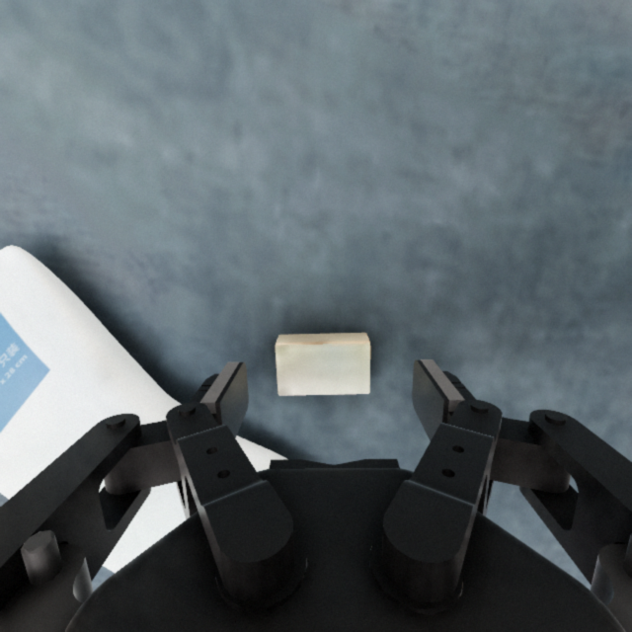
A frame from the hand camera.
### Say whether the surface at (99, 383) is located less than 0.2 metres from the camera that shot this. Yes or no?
Yes.

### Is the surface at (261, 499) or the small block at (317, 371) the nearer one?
surface at (261, 499)

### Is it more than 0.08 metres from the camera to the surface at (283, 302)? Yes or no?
Yes.

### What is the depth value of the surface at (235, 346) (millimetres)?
168

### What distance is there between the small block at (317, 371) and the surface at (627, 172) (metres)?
0.153

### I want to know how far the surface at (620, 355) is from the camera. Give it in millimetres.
166

